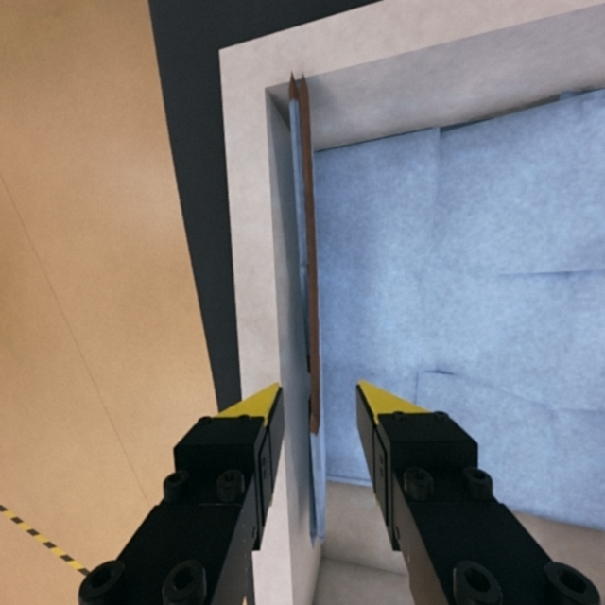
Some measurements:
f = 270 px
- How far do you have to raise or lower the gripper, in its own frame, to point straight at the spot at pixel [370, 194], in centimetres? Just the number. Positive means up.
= 10.8
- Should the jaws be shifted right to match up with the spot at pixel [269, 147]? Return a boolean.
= False
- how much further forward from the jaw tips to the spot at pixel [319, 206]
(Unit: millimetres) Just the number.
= 79
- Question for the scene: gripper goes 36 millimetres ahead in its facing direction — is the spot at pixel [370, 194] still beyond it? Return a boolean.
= True
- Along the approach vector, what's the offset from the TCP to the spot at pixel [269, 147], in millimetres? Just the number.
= 25
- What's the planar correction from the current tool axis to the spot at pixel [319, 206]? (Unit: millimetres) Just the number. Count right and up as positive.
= (1, 103)
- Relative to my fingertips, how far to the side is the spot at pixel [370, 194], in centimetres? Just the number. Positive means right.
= 3.3
